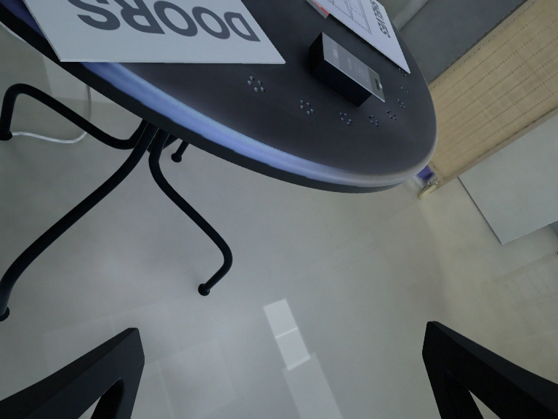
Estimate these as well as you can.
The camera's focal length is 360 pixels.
Along the camera's viewing axis, the white cord seen at 80,137 is 97.7 cm out.
Along the camera's viewing axis, the white shelf booklet seen at 383,34 is 57.8 cm out.
Along the camera's viewing axis, the point at 227,69 is 28.3 cm out.
Along the camera's viewing axis, the small box seen at 357,75 is 37.5 cm out.
